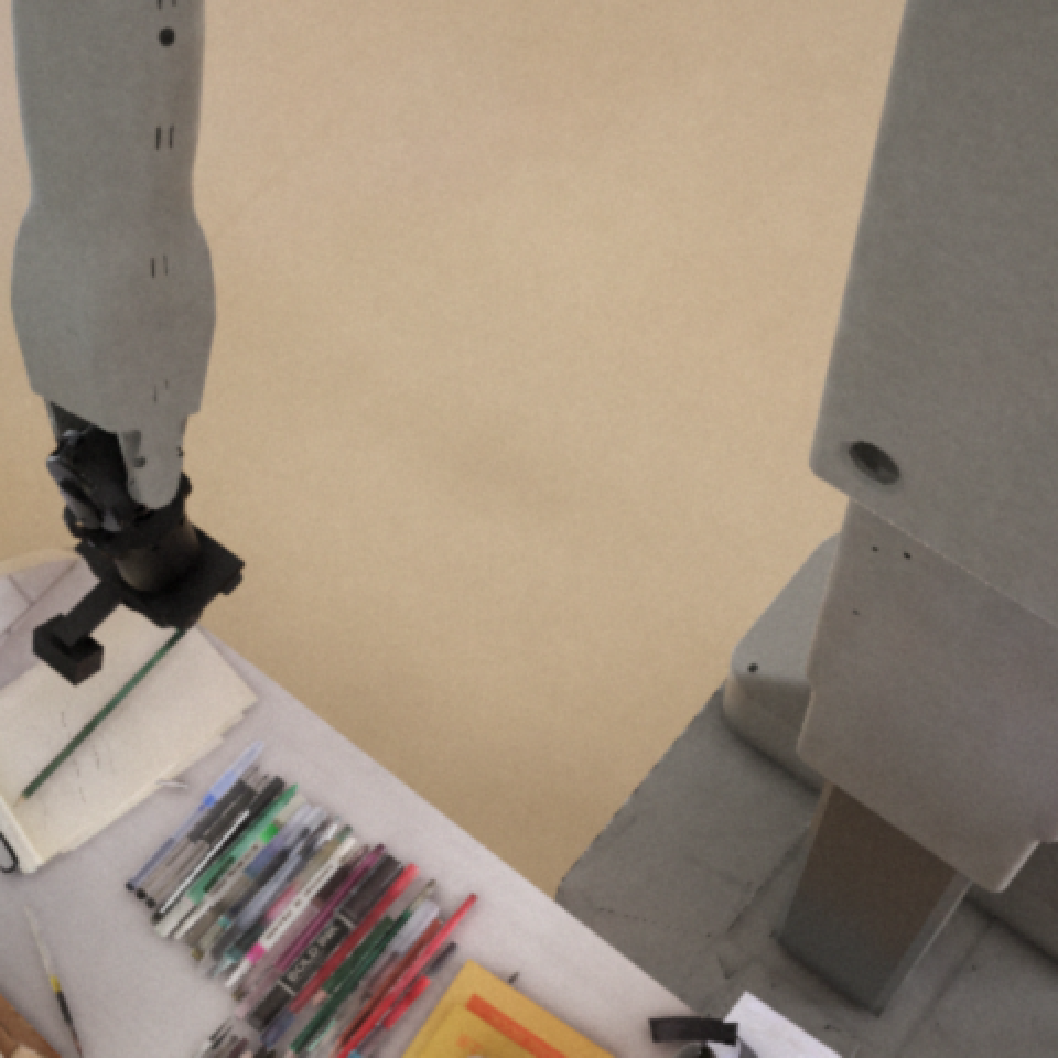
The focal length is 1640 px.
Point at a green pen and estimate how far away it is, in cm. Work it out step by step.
Pixel: (192, 898)
Endpoints: (158, 932), (298, 784)
Size in the image = sqrt((298 - 158)^2 + (932 - 784)^2) = 204 px
Physical size ≈ 13.9 cm
Distance from the camera = focal length * physical size / size in the image = 1640 * 13.9 / 204 = 111.7 cm
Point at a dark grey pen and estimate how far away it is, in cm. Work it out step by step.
Pixel: (142, 891)
Endpoints: (139, 896), (259, 765)
Size in the image = sqrt((259 - 139)^2 + (896 - 765)^2) = 178 px
Physical size ≈ 12.3 cm
Distance from the camera = focal length * physical size / size in the image = 1640 * 12.3 / 178 = 113.3 cm
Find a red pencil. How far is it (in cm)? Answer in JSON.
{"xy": [402, 986], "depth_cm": 109.0}
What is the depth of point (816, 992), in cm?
154.9
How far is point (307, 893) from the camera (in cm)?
112.6
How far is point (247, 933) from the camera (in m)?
1.111
